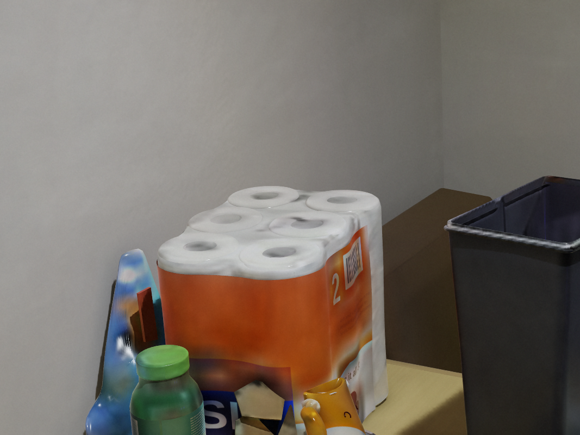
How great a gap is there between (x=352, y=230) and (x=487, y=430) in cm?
32.4

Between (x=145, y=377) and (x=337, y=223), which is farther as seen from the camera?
(x=337, y=223)

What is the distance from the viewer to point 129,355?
138.6 cm

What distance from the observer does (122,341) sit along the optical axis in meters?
1.39

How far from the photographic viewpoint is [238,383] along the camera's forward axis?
50.56 inches

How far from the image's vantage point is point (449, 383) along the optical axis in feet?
5.06

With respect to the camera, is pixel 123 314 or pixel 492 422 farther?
pixel 123 314

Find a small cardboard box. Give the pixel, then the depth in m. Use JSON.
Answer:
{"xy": [254, 397], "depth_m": 1.239}

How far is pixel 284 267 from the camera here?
3.977ft

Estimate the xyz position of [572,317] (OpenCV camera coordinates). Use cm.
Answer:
(29.0, 10.3, 107.2)

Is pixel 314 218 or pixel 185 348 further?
pixel 314 218

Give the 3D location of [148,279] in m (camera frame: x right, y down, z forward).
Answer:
(-0.191, 0.084, 1.421)

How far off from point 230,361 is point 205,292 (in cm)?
9.3

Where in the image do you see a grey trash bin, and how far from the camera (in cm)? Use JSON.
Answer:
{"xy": [537, 303], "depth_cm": 107.6}

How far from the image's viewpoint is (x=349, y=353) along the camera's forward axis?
1.37 m

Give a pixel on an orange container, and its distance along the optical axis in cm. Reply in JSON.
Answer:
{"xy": [330, 411], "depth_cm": 118.1}

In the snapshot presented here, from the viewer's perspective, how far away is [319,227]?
1.33 metres

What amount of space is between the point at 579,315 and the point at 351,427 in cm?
28.8

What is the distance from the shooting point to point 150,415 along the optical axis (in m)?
1.21

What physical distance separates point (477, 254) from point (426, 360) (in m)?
0.70
